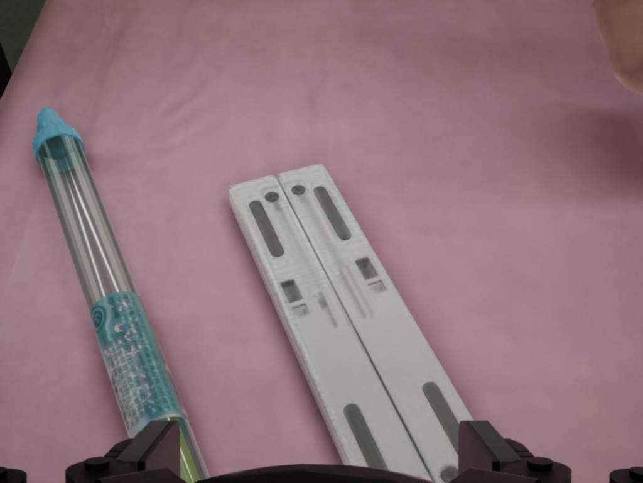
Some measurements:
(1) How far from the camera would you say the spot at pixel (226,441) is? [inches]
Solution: I'd say 13.8 inches.
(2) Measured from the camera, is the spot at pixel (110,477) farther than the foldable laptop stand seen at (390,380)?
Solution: No.
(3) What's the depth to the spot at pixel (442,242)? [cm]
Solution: I'd estimate 43.6 centimetres.
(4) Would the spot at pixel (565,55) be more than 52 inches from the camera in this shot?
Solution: No.
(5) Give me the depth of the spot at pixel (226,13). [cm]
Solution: About 60.8 centimetres from the camera.
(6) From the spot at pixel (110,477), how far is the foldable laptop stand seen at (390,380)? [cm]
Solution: They're about 23.7 centimetres apart.
